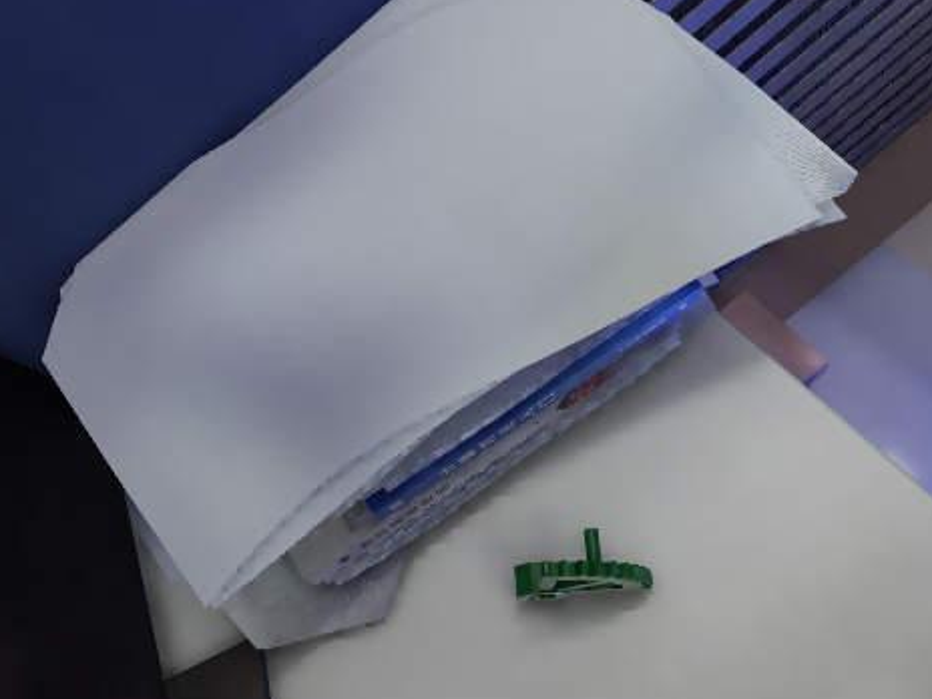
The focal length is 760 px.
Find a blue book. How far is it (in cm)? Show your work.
Pixel: (575, 372)
Edges: (371, 511), (702, 290)
Size in the image = √((702 − 371)² + (511 − 290)²) = 398 px
Actual size ≈ 22.3 cm
Depth = focal length × actual size / size in the image = 760 × 22.3 / 398 = 42.6 cm
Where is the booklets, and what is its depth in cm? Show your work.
Pixel: (619, 382)
Edges: (335, 584), (680, 337)
Size in the image = √((680 − 335)² + (584 − 337)²) = 424 px
Actual size ≈ 26.2 cm
Depth = focal length × actual size / size in the image = 760 × 26.2 / 424 = 47.0 cm
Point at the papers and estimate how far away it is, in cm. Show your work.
Pixel: (515, 205)
Edges: (88, 433), (708, 50)
Size in the image = √((708 − 88)² + (433 − 50)²) = 729 px
Actual size ≈ 40.2 cm
Depth = focal length × actual size / size in the image = 760 × 40.2 / 729 = 41.9 cm
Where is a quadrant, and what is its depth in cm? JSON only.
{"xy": [609, 577], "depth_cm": 39.9}
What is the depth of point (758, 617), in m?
0.417
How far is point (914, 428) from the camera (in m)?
1.077
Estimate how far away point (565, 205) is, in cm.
40.6
